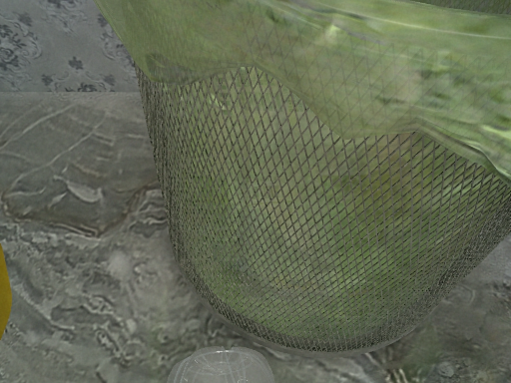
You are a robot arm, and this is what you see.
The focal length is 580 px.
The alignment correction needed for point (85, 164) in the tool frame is 0.140 m to the left and 0.128 m down.
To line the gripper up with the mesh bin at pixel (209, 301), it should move 0.037 m to the left and 0.186 m down.
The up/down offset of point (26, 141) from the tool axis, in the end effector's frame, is 0.115 m down.
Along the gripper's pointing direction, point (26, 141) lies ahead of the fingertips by 0.358 m.
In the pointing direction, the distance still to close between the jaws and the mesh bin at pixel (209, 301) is 0.242 m.
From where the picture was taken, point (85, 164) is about 0.457 m away.
